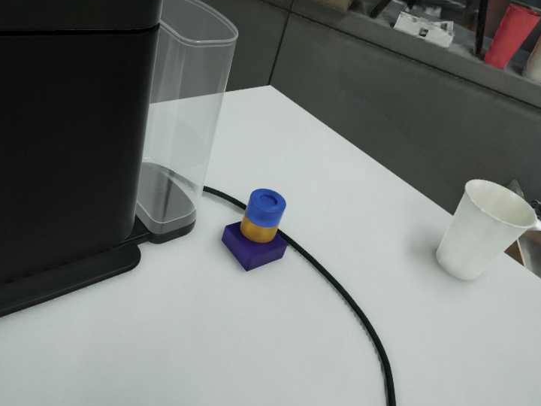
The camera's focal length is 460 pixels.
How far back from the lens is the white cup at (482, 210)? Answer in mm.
531 mm
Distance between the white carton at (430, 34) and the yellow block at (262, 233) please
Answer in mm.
994 mm
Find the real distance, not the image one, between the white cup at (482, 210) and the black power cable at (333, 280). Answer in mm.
189 mm
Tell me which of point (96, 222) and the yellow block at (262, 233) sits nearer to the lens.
point (96, 222)
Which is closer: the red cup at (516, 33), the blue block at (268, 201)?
the blue block
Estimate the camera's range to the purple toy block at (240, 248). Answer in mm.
500 mm
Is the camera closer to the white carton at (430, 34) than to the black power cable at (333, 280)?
no
